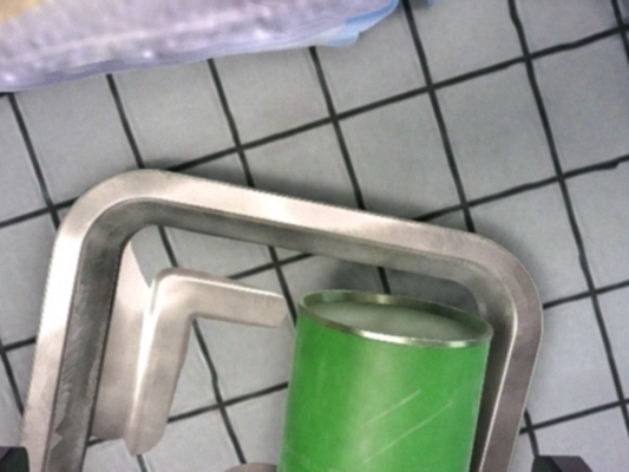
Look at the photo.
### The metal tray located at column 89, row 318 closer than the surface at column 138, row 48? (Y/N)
N

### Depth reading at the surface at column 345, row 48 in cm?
31 centimetres

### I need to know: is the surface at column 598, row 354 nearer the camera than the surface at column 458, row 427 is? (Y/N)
N

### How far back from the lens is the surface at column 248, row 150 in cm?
32 centimetres

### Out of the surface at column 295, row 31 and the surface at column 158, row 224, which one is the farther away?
the surface at column 158, row 224

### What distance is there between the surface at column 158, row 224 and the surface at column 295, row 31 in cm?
13 centimetres

